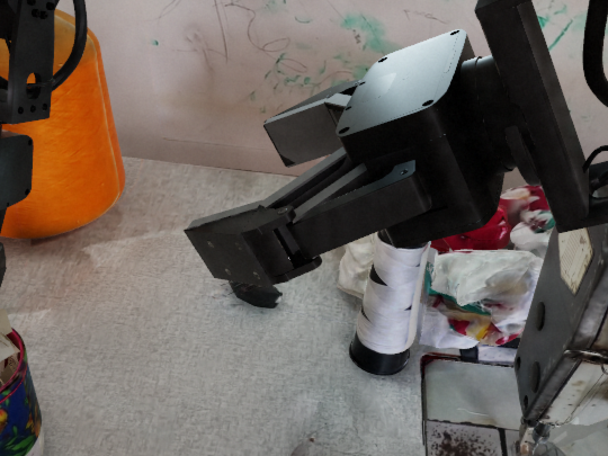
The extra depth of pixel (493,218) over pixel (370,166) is 29.0cm.
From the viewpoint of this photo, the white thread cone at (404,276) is 51.1cm away.
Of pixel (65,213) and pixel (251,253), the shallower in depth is pixel (251,253).
